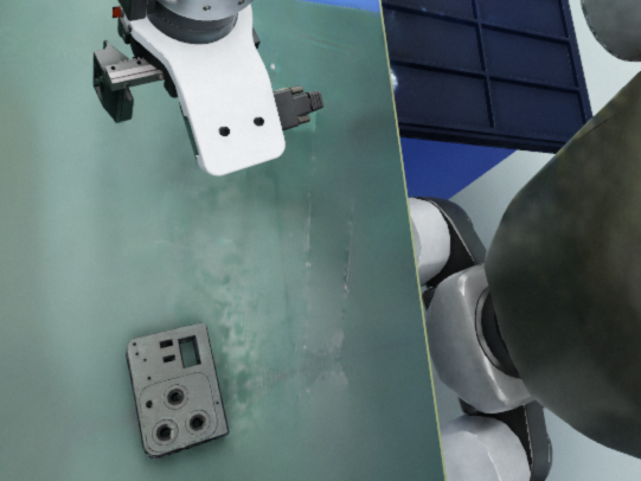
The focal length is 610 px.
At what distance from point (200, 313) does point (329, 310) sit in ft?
0.317

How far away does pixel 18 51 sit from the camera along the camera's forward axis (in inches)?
18.91

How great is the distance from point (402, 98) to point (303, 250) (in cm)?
39.5

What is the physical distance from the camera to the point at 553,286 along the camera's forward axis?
1.141 feet

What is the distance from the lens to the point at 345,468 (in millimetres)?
462

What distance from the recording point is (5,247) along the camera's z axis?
442 mm

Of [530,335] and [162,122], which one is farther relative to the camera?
[162,122]

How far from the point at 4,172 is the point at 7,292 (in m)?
0.083

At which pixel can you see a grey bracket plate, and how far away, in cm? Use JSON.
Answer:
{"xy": [198, 377], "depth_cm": 43.1}

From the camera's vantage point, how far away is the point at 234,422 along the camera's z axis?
0.450 m

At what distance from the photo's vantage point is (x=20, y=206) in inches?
17.77

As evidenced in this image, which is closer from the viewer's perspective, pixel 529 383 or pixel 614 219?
pixel 614 219

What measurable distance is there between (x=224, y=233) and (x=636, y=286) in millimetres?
307

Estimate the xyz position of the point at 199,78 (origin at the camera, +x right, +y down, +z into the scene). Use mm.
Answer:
(-61, -84, 325)

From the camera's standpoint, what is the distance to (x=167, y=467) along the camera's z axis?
0.432m

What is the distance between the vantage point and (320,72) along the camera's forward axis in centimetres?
55.1

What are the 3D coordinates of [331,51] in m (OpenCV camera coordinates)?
(0.011, -0.175, 0.560)

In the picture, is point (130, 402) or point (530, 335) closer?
point (530, 335)
